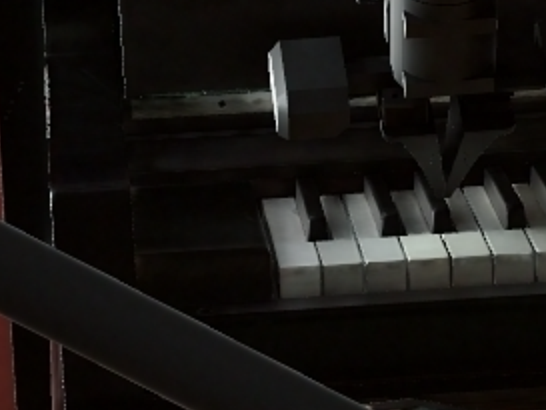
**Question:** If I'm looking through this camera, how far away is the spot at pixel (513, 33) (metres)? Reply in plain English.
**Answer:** Seen from the camera, the spot at pixel (513, 33) lies at a depth of 1.97 meters.

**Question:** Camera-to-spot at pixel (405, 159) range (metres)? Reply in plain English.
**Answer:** The spot at pixel (405, 159) has a depth from the camera of 1.96 meters.

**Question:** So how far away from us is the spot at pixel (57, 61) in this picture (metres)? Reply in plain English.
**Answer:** The distance from the camera to the spot at pixel (57, 61) comes out to 2.03 meters.

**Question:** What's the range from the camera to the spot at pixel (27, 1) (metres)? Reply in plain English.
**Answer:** The distance between the lens and the spot at pixel (27, 1) is 2.07 meters.

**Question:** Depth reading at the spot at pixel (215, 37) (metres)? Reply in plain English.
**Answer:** From the viewpoint of this photo, the spot at pixel (215, 37) is 1.96 meters away.

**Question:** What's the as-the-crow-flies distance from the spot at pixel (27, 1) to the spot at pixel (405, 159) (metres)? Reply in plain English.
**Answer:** Between the spot at pixel (27, 1) and the spot at pixel (405, 159), the distance is 0.27 meters.

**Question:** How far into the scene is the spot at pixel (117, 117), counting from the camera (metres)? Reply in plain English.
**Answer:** The spot at pixel (117, 117) sits 1.91 meters from the camera.

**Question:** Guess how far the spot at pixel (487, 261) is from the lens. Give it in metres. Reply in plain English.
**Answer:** The estimated depth of the spot at pixel (487, 261) from the camera is 1.83 meters.

